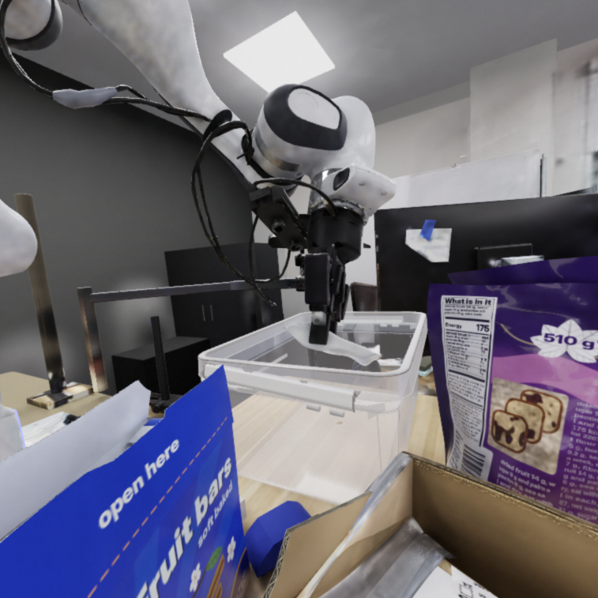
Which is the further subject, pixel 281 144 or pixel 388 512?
pixel 281 144

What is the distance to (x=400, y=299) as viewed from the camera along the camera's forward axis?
649 mm

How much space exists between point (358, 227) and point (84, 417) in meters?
0.333

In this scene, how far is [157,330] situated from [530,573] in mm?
671

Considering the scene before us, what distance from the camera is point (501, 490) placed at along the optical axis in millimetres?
168

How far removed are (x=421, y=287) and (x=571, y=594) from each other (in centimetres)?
53.9

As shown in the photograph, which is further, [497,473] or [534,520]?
[497,473]

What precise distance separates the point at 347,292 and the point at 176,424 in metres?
0.316

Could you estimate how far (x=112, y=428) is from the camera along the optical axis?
18.9cm

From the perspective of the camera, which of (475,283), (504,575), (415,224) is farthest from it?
(415,224)

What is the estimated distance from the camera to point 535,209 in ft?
2.098

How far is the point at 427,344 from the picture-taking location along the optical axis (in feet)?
2.191

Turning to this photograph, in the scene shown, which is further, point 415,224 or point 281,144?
point 415,224

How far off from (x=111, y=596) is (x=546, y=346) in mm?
307

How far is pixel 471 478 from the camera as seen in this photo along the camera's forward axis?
179 millimetres

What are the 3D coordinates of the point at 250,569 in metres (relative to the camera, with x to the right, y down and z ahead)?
(-0.040, 0.223, 0.242)

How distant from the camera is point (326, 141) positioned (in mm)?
365

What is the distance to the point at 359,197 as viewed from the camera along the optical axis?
35.8 cm

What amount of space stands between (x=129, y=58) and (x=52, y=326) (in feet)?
2.304

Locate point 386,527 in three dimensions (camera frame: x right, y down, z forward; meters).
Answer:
(0.054, 0.140, 0.181)

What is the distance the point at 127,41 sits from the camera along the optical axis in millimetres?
340

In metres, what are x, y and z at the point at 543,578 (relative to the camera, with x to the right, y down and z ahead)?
(0.132, 0.150, 0.158)

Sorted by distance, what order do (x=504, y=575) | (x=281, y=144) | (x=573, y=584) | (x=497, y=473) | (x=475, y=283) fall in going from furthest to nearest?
(x=281, y=144)
(x=475, y=283)
(x=497, y=473)
(x=504, y=575)
(x=573, y=584)
